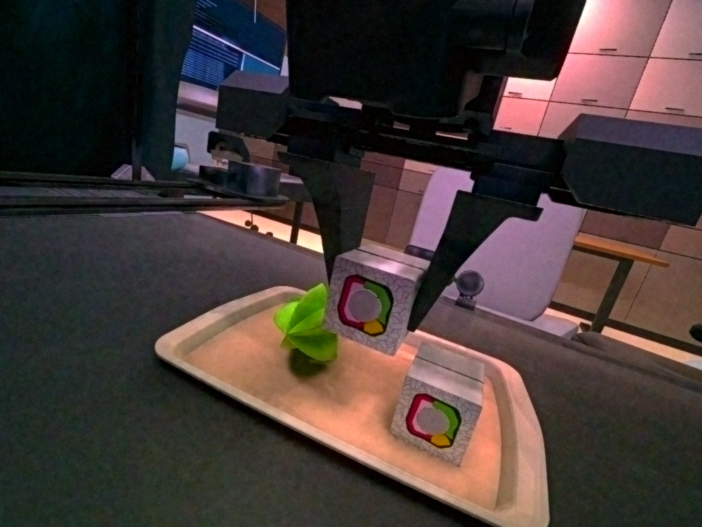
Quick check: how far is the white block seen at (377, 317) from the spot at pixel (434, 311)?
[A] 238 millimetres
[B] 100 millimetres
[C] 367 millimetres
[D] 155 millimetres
A
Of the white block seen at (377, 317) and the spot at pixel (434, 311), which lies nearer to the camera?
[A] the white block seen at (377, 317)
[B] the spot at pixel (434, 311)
A
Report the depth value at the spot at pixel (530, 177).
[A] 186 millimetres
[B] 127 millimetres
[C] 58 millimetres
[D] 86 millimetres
B
